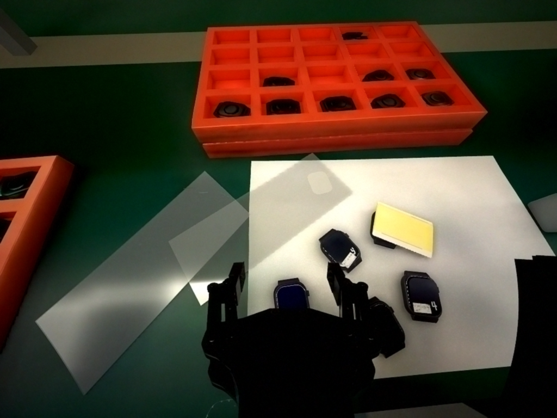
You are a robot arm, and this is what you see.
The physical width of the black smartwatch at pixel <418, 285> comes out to 4.3 centimeters.
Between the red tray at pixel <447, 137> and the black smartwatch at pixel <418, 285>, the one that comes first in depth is the black smartwatch.
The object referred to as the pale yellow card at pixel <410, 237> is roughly 8.5 centimeters long.
